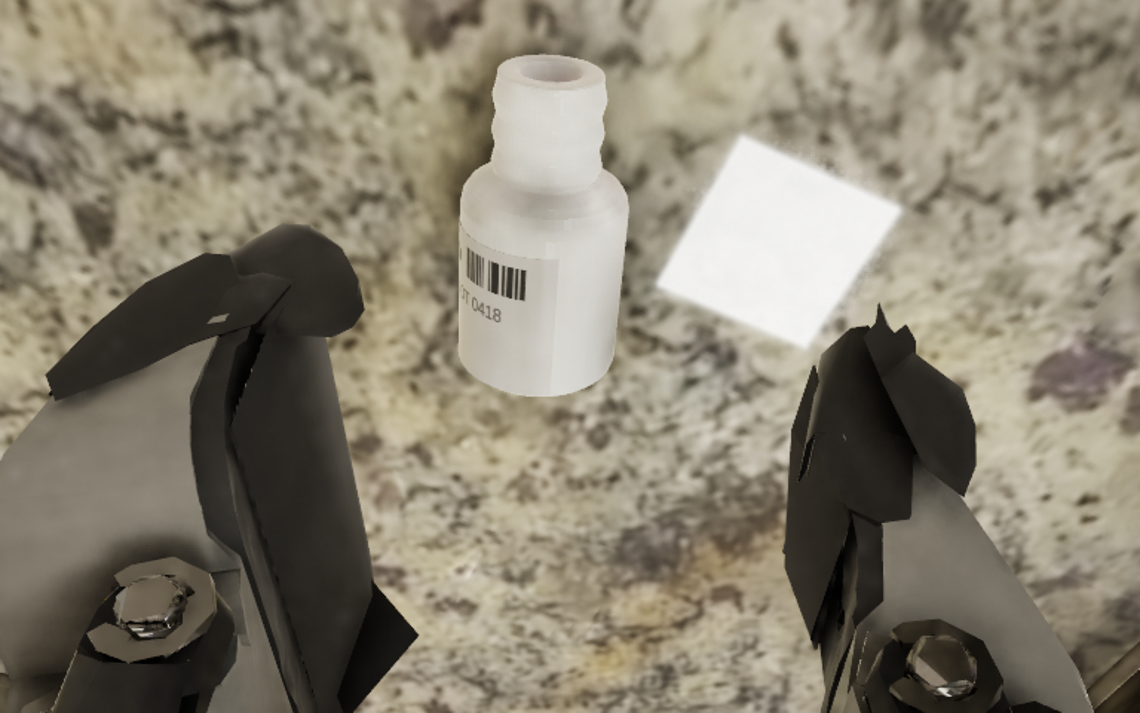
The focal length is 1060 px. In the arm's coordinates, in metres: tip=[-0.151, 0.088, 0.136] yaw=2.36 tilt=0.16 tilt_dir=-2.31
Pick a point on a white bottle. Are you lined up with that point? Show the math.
White bottle: pixel (545, 250)
Going straight down, the gripper lands at: (590, 149)
Gap right in the image ≈ -0.008 m
Gap up in the image ≈ -0.015 m
Image right, in the arm's axes = (cos(yaw), sin(yaw)) = (cos(2.36), sin(2.36)) = (-0.710, 0.704)
Image up, in the arm's axes = (-sin(yaw), cos(yaw)) = (-0.704, -0.710)
Move = gap right * image right + gap up * image up = -0.008 * (-0.710, 0.704) + (-0.015) * (-0.704, -0.710) = (0.016, 0.005) m
Target = tip + move = (-0.151, 0.088) + (0.016, 0.005) = (-0.135, 0.093) m
Length of the move = sqrt(0.016^2 + 0.005^2) = 0.017 m
Lined up (within 0.02 m)? 0.017 < 0.02, so yes
